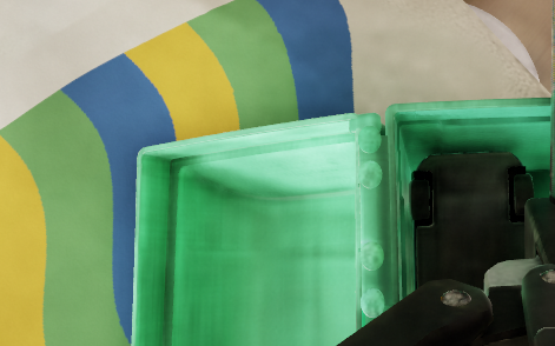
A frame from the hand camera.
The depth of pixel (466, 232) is 0.182 m.
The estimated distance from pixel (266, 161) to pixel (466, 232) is 0.059 m.
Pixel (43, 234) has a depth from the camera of 0.241 m.
